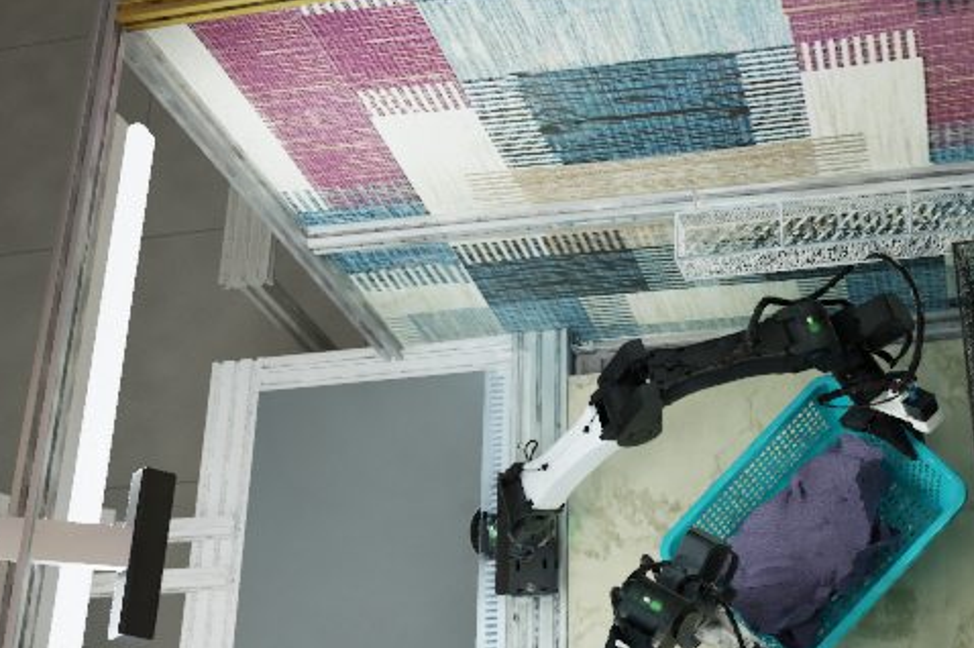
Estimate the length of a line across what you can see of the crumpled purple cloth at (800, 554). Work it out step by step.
True size ≈ 27.3 cm
Opposite edges: (743, 619), (880, 466)
Size in pixels = √((880 − 743)² + (619 − 466)²) = 205 px
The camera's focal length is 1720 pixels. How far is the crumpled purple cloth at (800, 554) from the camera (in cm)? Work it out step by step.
Depth = focal length × true size ÷ size in pixels = 1720 × 27.3 ÷ 205 = 229.1 cm
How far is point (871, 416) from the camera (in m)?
2.212
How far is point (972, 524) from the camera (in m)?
2.331
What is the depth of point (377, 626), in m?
2.511
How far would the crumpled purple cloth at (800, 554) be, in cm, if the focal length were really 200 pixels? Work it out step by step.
Depth = focal length × true size ÷ size in pixels = 200 × 27.3 ÷ 205 = 26.6 cm
